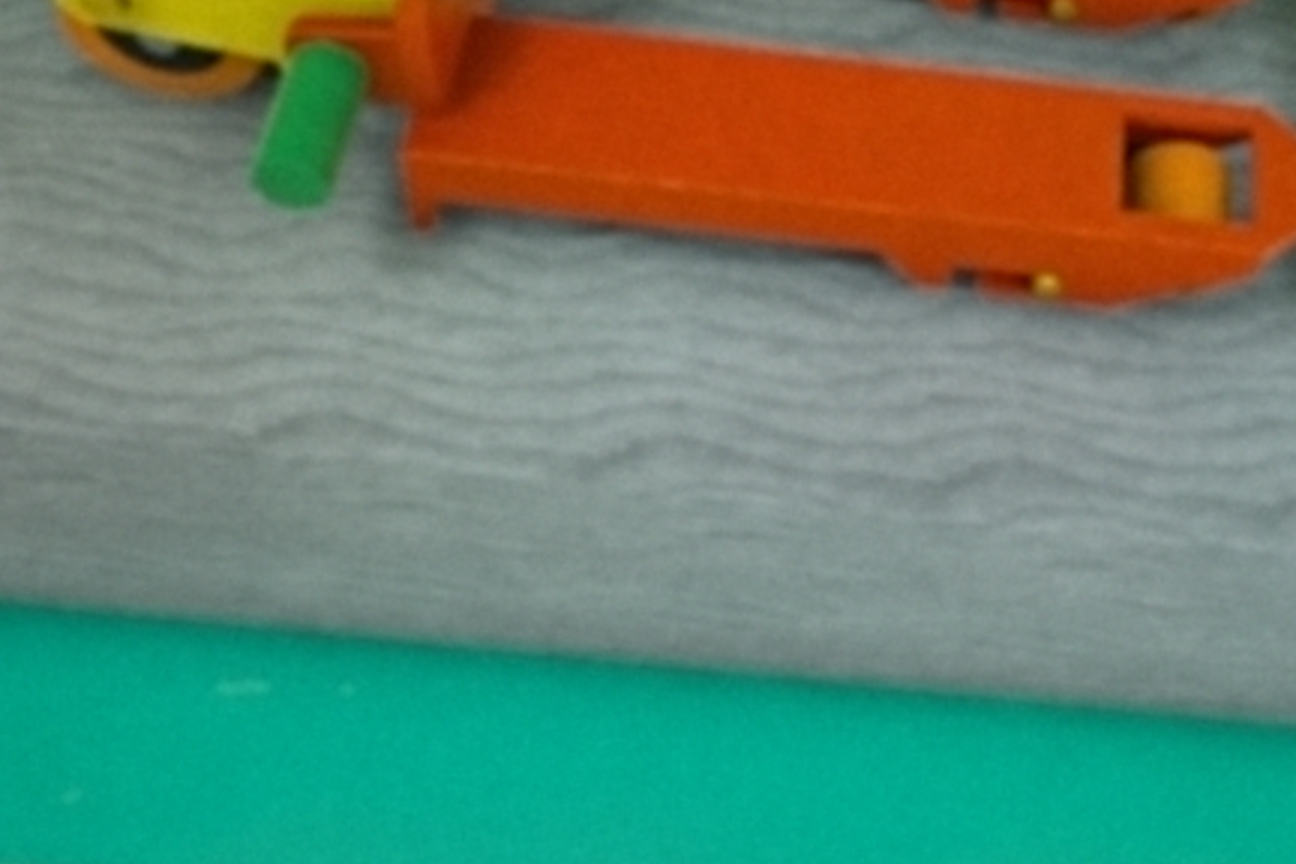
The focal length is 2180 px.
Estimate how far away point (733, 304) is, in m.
0.427
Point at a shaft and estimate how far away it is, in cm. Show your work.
Pixel: (283, 163)
Edge pixels: (284, 206), (337, 45)
Size in pixels = sqrt((337 - 284)^2 + (206 - 45)^2) = 169 px
Actual size ≈ 3.1 cm
Depth = focal length * actual size / size in pixels = 2180 * 3.1 / 169 = 40.0 cm
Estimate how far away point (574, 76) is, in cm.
42.3
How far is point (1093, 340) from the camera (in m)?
0.430
